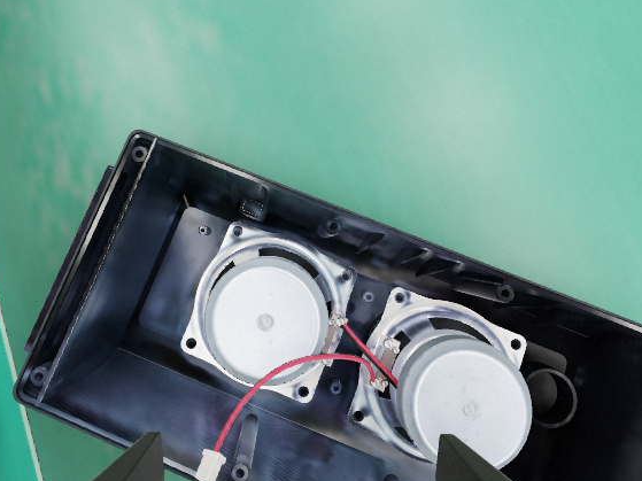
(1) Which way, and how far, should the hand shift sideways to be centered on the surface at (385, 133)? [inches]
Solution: right 1.8 inches
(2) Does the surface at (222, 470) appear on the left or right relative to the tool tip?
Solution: left
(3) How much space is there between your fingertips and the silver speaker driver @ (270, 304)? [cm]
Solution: 6.0 centimetres
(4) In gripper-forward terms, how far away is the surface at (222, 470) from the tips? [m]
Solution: 0.031 metres
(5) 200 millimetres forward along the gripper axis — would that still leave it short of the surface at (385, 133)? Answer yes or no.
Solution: no
